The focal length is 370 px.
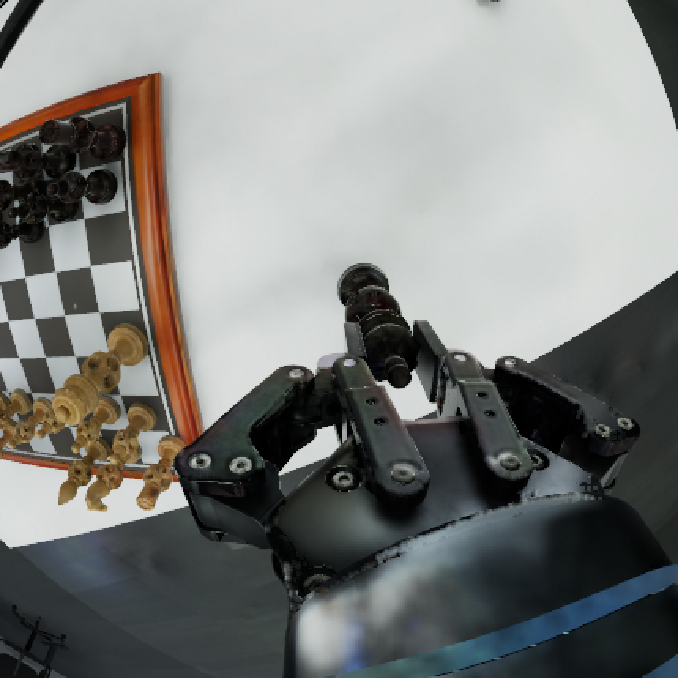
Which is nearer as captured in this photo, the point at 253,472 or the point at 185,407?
the point at 253,472

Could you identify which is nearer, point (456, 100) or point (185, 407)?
point (456, 100)

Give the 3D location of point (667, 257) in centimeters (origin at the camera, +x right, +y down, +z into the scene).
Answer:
(37.4, -9.0, 29.4)

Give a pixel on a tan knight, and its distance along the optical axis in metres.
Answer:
[106, 473], 0.255 metres

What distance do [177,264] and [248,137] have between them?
0.367ft

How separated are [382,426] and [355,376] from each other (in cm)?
3.2

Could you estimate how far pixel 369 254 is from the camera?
0.908ft

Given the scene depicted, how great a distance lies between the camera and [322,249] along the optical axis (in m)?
0.273

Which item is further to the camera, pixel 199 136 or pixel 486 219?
pixel 486 219

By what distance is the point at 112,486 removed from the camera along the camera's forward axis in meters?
0.256

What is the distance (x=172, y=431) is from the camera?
0.303 meters

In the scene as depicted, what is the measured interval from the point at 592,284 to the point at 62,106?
0.493 meters

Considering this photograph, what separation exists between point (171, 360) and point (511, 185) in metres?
0.313

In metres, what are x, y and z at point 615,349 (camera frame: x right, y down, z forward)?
(1.119, 0.042, 1.201)

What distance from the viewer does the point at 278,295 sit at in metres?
0.284

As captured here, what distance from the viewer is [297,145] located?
0.794 ft

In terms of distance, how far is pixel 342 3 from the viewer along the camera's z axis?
19.9 centimetres

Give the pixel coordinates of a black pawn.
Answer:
(73, 189)

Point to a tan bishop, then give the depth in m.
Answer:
[74,469], 0.255 m

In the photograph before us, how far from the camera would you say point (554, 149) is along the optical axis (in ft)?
0.822

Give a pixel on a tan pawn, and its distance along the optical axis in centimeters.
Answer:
[139, 421], 27.7 centimeters
